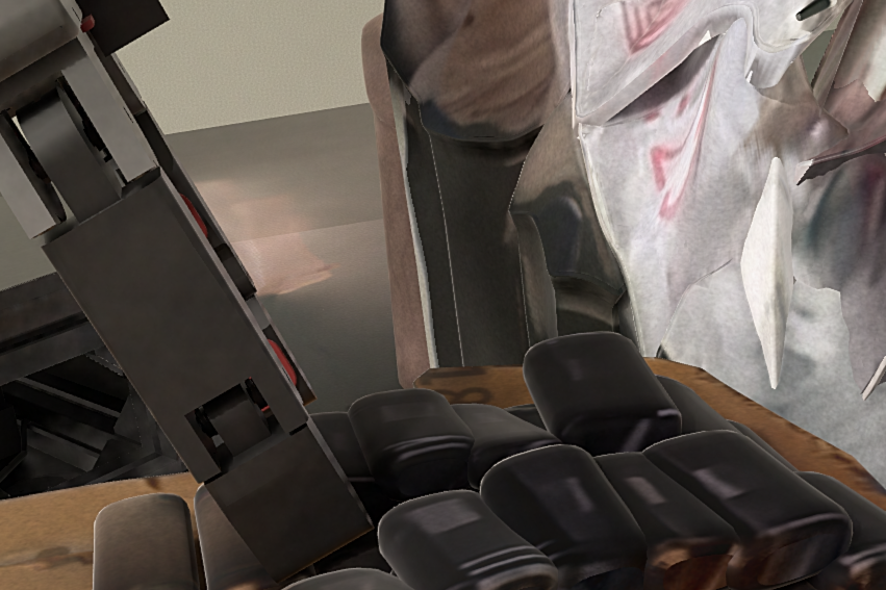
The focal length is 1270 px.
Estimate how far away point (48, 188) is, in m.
0.383
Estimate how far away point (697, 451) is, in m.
0.429
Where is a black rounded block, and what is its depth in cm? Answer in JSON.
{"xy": [607, 408], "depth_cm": 44.4}
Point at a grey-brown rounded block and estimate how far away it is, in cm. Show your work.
Position in the image: (128, 578)
Endpoints: (92, 575), (196, 562)
Size in pixels = √((196 − 92)² + (575 − 562)²) = 105 px
True size ≈ 3.7 cm
Depth = focal length × true size / size in pixels = 1270 × 3.7 / 105 = 44.8 cm
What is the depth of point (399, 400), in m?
0.498
